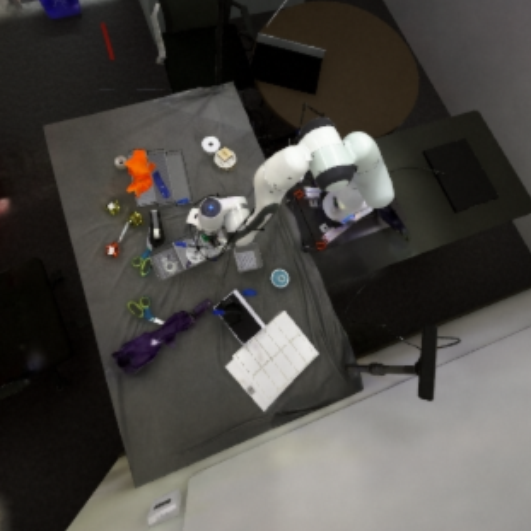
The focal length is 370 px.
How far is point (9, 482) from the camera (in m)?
1.852
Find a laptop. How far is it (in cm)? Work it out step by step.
Position in the image: (301, 64)
Opposite edges: (253, 55), (318, 72)
Apparent size = √((318 − 253)² + (72 − 55)²) = 67 px
Physical size ≈ 35.3 cm
Distance from the camera = focal length × physical size / apparent size = 370 × 35.3 / 67 = 194.9 cm
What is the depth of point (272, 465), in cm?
105.3
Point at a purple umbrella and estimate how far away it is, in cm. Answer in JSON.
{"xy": [142, 350], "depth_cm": 135.8}
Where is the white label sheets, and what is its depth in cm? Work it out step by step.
Position in the image: (274, 342)
Opposite edges: (249, 379), (302, 332)
Apparent size = √((302 − 249)² + (379 − 332)²) = 71 px
Physical size ≈ 27.8 cm
Distance from the camera = focal length × physical size / apparent size = 370 × 27.8 / 71 = 144.9 cm
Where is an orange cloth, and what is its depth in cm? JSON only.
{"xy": [135, 168], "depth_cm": 152.4}
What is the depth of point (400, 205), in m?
1.723
